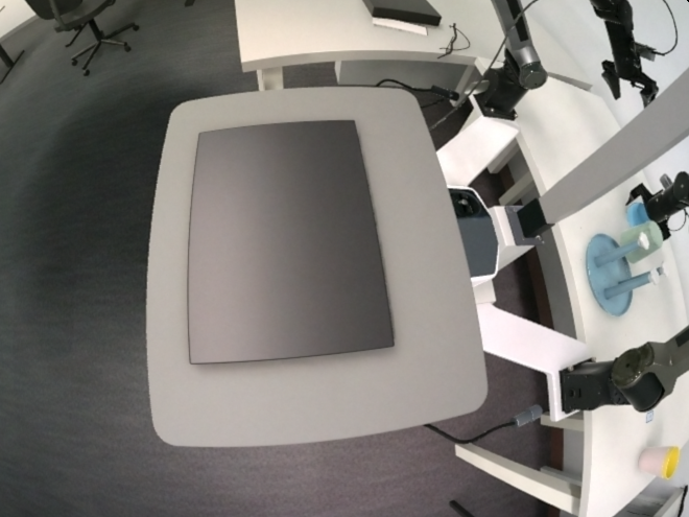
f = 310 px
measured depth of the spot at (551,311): 1192 millimetres
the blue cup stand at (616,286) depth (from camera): 452 millimetres
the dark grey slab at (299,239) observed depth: 358 millimetres
